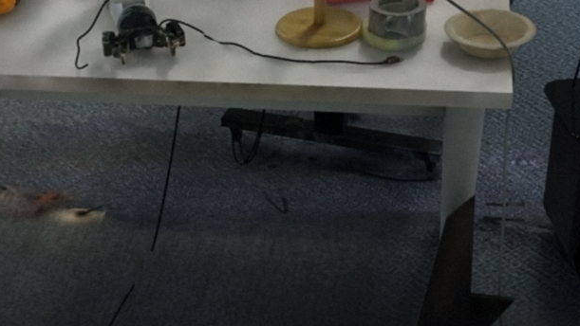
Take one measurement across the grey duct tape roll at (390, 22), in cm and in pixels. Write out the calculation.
Actual size ~ 10.0 cm
Edge pixels: (369, 14), (425, 17)
Apparent size = sqrt((425 - 369)**2 + (17 - 14)**2) = 56 px
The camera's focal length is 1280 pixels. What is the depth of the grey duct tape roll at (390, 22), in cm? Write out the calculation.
Distance from the camera = focal length * actual size / apparent size = 1280 * 10.0 / 56 = 228.6 cm
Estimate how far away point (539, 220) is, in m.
3.139
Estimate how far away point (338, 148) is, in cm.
348.2
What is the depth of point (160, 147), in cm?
355.4
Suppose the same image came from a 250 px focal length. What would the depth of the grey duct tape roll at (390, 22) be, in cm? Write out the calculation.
Distance from the camera = focal length * actual size / apparent size = 250 * 10.0 / 56 = 44.6 cm
